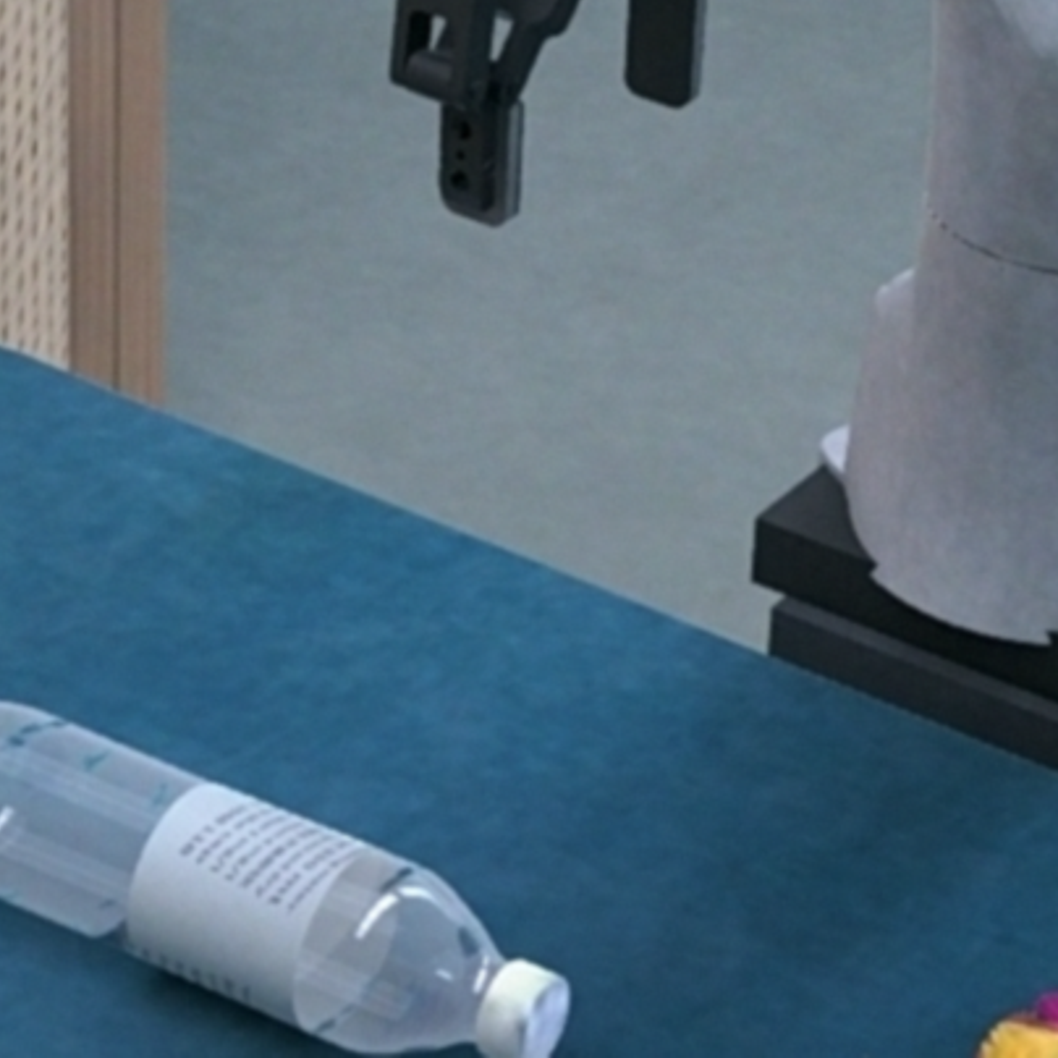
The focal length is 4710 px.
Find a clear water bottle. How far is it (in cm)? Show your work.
Pixel: (119, 855)
Opposite edges: (167, 968), (240, 793)
Size in pixels = sqrt((240 - 167)^2 + (968 - 793)^2) = 190 px
Physical size ≈ 5.9 cm
Depth = focal length * physical size / size in pixels = 4710 * 5.9 / 190 = 146.3 cm
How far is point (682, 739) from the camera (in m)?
1.633
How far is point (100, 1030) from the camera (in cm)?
148.0
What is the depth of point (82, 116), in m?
2.882
